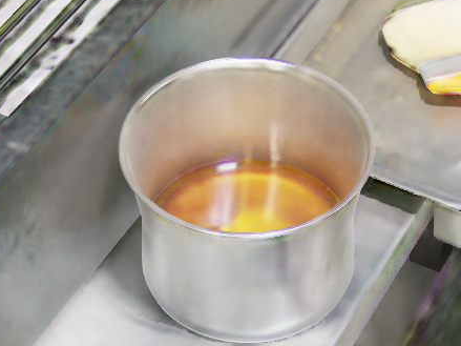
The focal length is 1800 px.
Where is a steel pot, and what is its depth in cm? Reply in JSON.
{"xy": [263, 243], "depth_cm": 93.8}
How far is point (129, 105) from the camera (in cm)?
101.0
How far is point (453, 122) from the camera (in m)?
1.125
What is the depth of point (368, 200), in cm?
108.2
